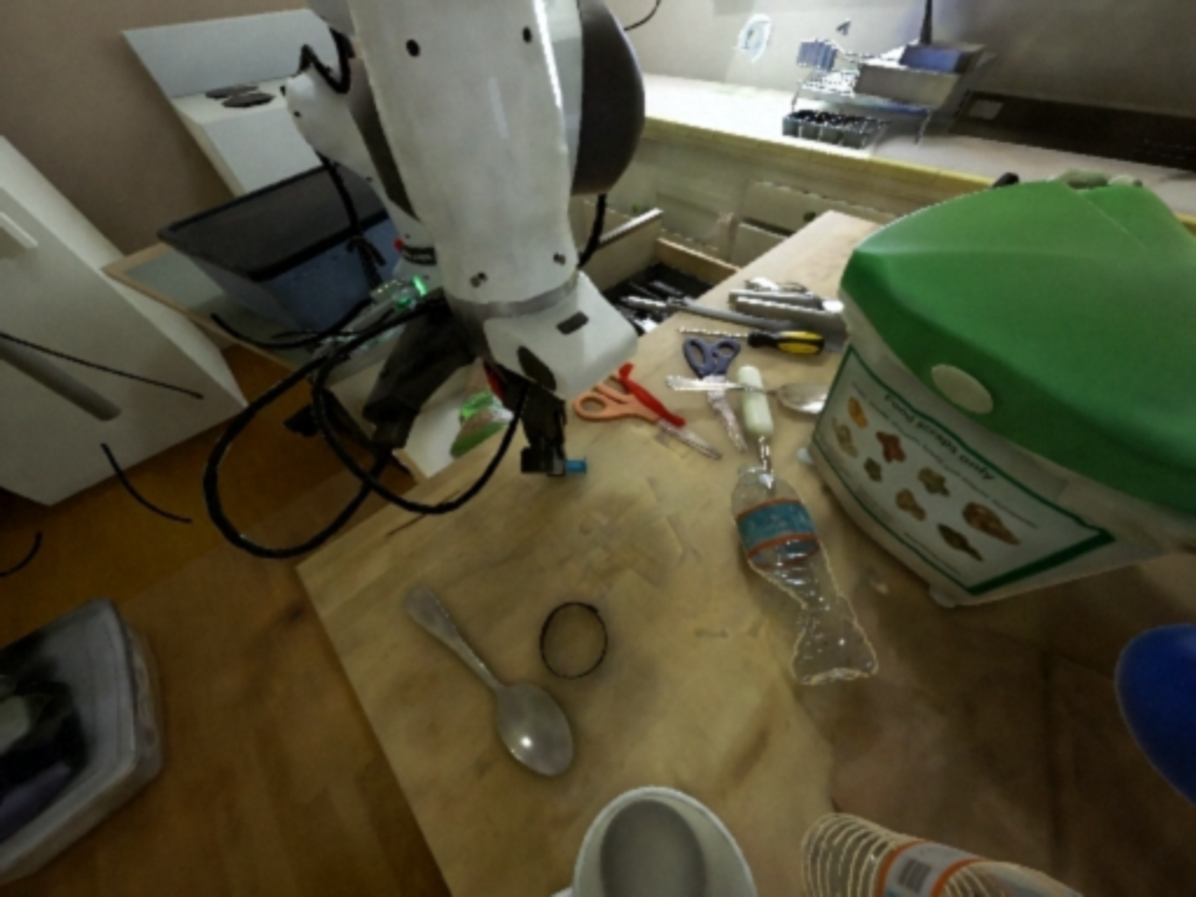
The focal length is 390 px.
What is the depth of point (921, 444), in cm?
28.1
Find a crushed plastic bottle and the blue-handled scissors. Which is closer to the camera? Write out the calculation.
Crushed plastic bottle: at (781, 515), depth ≈ 32.2 cm
Blue-handled scissors: at (715, 360), depth ≈ 52.8 cm
Compare the depths: 32.2 < 52.8
Closer: crushed plastic bottle
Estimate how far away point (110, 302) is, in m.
1.29
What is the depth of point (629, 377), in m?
0.52
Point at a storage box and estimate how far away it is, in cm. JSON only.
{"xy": [106, 652], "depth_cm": 103.8}
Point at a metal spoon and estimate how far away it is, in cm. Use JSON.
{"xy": [531, 706], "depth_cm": 29.8}
